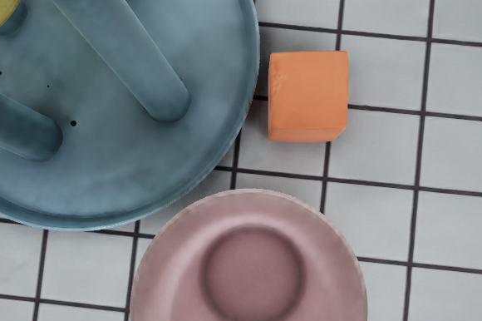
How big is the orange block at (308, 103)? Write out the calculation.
Real size ≈ 4.4 cm
Edge pixels: (308, 50), (308, 142)
Size in the image = 142 - 50 = 92 px
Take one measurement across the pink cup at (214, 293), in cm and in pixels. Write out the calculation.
Real size ≈ 7.6 cm
Edge pixels: (131, 293), (367, 293)
Size in the image = 367 - 131 = 236 px
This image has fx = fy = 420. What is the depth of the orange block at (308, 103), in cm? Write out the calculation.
Depth = focal length * real size / size in the image = 420 * 4.4 / 92 = 20.1 cm
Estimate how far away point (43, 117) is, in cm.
20.7
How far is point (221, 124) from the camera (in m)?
0.216
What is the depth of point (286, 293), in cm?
21.0
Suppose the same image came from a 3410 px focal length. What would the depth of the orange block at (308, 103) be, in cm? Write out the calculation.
Depth = focal length * real size / size in the image = 3410 * 4.4 / 92 = 163.1 cm
